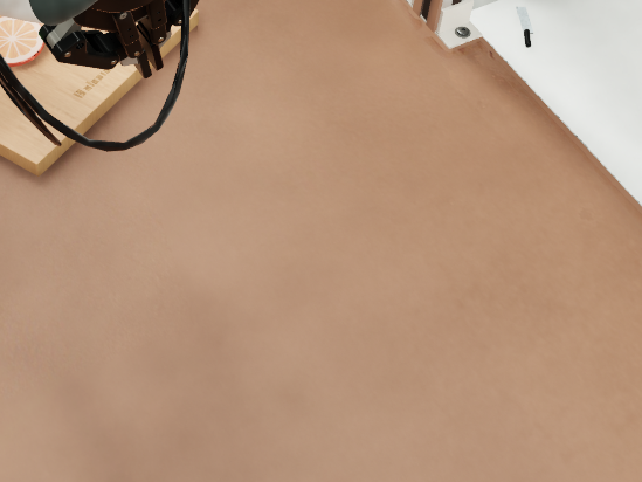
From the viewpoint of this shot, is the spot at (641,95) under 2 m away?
Yes
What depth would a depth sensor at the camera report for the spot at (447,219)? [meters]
Maybe 1.053 m.
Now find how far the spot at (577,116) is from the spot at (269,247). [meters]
The distance is about 0.334 m.
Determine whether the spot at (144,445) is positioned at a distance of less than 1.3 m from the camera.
Yes
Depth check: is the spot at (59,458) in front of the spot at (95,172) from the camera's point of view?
Yes
